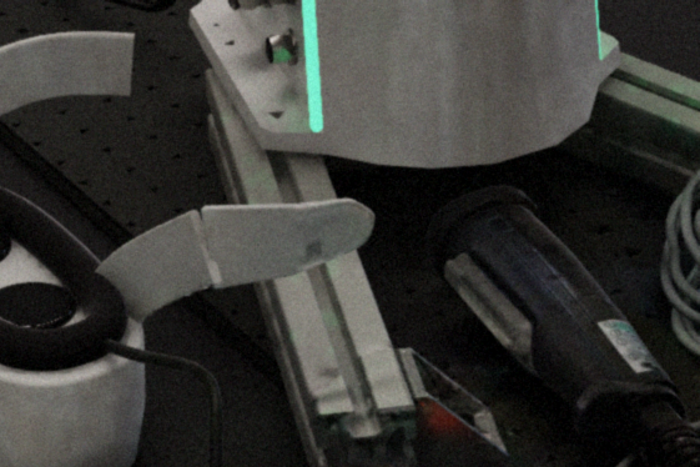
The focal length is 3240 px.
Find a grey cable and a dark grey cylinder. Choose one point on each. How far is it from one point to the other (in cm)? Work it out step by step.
Grey cable: pixel (669, 257), depth ~ 140.8 cm
Dark grey cylinder: pixel (550, 330), depth ~ 134.4 cm
Gap across the image ~ 6.6 cm
Depth gap = 140.8 - 134.4 = 6.4 cm
Straight-line distance = sqrt(gap across the image**2 + depth gap**2) = sqrt(6.6**2 + 6.4**2) = 9.2 cm
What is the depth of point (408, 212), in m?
1.511
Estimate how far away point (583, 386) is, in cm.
132.1
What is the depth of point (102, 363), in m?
1.298
